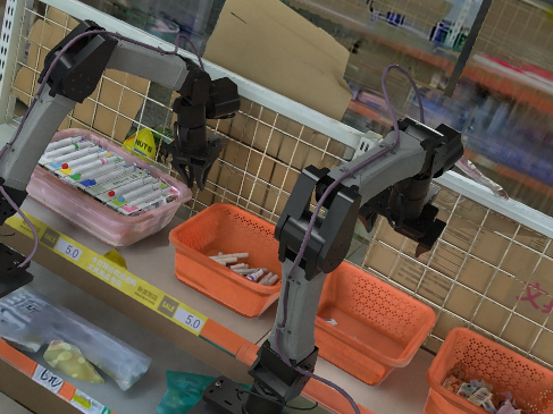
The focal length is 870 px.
<question>Estimate the distance that separates the translucent wrapper at 478,176 and the pink basket at 47,191. Roughly is fine.</question>
<answer>3 ft</answer>
<question>Estimate the distance that separates the orange basket at 526,381 and point 149,191. Roughly is fine.</question>
<answer>3 ft</answer>
<question>Estimate the distance that separates the tall cardboard sheet at 266,35 and the translucent plastic bag at 26,330. Roughly is fine.</question>
<answer>3 ft</answer>
<question>Estimate the distance that separates point 110,183 and point 340,202. Roughly is fine.</question>
<answer>3 ft</answer>
<question>Estimate the distance that separates point 6,389 and point 234,5. Roughly is fine.</question>
<answer>4 ft</answer>
<question>Depth estimate for the translucent plastic bag at 26,330, please. Roughly is fine.</question>
<answer>6 ft</answer>
